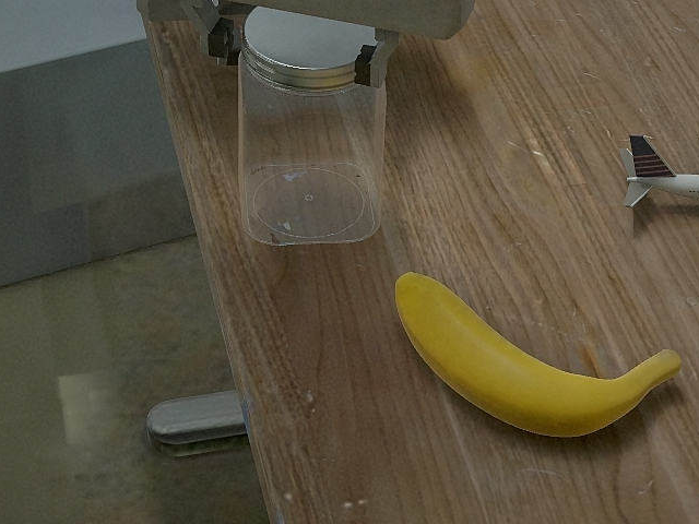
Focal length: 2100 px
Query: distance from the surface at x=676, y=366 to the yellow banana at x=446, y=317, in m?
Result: 0.132
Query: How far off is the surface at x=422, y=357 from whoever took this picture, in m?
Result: 1.194
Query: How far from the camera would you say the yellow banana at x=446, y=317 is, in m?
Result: 1.180
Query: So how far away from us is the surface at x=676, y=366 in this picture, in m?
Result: 1.178
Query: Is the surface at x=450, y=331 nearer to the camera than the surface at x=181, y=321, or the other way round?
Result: surface at x=450, y=331
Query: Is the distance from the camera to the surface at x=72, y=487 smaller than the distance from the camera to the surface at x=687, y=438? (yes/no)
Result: no
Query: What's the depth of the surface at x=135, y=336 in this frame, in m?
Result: 2.497
